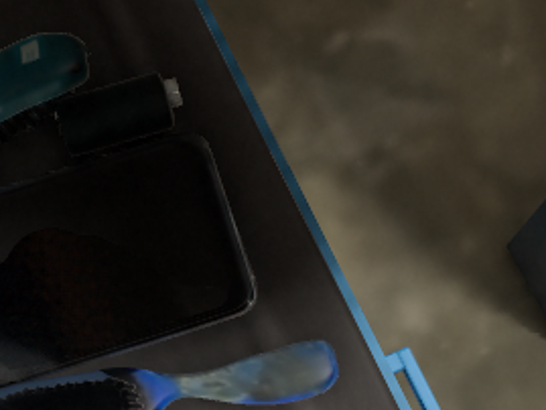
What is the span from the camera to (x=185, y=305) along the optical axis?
0.553m

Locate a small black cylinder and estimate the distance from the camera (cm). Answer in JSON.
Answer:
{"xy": [112, 120], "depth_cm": 55.8}

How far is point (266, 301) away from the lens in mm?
569

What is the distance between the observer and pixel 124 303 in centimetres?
55.4

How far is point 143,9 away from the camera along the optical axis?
60.2 cm

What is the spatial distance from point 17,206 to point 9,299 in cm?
4.2

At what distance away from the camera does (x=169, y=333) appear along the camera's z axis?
550 millimetres

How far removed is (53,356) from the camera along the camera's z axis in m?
0.549

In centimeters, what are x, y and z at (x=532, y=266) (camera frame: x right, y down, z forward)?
(31.3, 7.3, 160.5)

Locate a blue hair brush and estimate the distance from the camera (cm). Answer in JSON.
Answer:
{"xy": [283, 376], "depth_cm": 54.5}

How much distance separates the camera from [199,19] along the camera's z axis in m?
0.601

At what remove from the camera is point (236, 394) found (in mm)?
545

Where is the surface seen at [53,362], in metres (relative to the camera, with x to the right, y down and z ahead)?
(-0.094, 0.068, 0.548)
